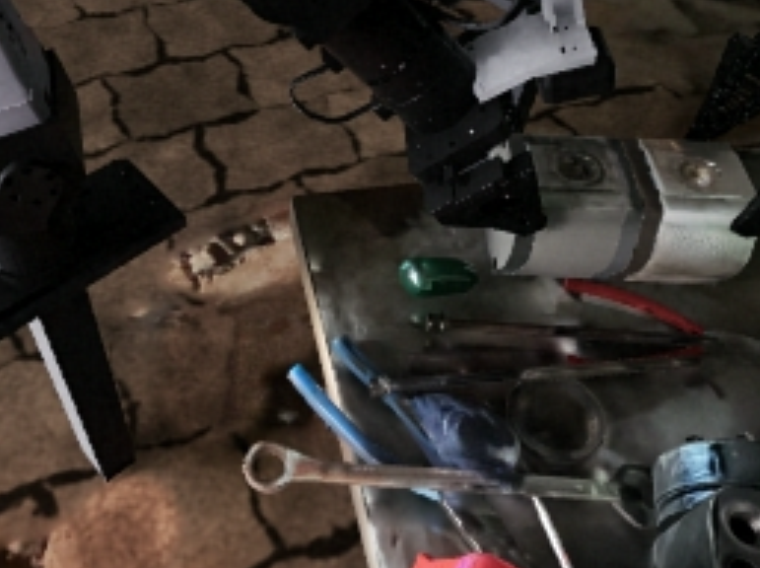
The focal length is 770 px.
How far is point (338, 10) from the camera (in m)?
0.399
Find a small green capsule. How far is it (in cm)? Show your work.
Location: (459, 282)
Edges: (399, 278), (478, 278)
Apparent size = 478 - 399 = 79 px
Real size ~ 5.6 cm
Distance = focal length * real size / apparent size = 770 * 5.6 / 79 = 54.6 cm
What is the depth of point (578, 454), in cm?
48.6
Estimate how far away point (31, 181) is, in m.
0.448
